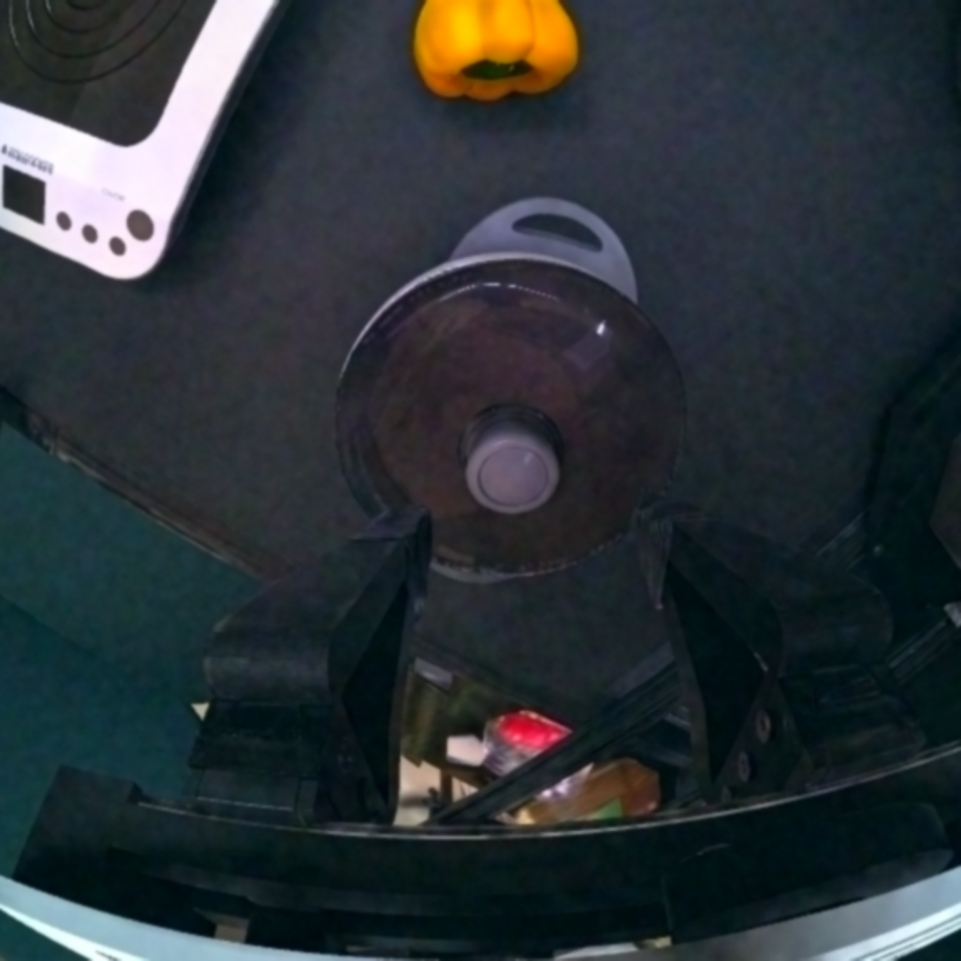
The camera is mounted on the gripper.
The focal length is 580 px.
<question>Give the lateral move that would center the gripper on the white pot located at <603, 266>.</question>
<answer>right 0.9 inches</answer>
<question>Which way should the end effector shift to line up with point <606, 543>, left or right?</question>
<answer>right</answer>
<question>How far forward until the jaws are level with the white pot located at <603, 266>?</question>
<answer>about 2.1 inches</answer>
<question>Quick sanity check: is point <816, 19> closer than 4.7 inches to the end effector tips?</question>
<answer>no</answer>
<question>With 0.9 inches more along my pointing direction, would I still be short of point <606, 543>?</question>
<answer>yes</answer>
